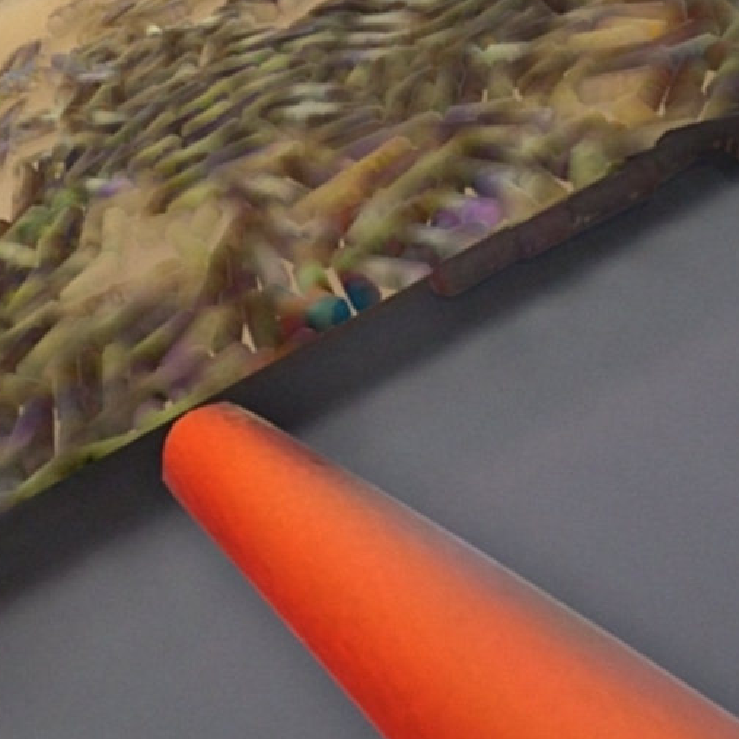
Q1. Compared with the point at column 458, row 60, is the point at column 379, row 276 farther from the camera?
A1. No.

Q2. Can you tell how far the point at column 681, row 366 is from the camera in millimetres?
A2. Along the camera's viewing axis, the point at column 681, row 366 is 58 mm out.

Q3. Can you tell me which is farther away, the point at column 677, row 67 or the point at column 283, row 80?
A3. In this photo, of the point at column 677, row 67 and the point at column 283, row 80, the more distant one is the point at column 283, row 80.

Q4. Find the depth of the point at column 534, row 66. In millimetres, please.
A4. The range from the camera to the point at column 534, row 66 is 90 mm.

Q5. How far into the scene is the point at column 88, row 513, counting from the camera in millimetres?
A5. The range from the camera to the point at column 88, row 513 is 62 mm.

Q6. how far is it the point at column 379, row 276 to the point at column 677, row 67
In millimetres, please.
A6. The vector from the point at column 379, row 276 to the point at column 677, row 67 has a length of 46 mm.

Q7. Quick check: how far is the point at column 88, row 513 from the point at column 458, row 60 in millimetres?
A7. The straight-line distance between the point at column 88, row 513 and the point at column 458, row 60 is 78 mm.

